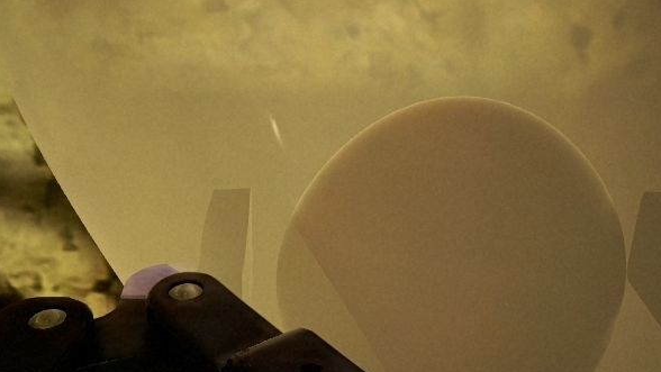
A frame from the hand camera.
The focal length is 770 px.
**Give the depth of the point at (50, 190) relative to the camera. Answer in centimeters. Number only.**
16.8

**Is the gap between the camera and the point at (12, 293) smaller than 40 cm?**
Yes

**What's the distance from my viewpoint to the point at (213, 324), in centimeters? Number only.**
10.3

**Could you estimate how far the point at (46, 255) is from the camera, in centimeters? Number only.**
17.4

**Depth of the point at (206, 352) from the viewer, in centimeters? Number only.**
9.8

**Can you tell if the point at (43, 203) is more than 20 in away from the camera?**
No

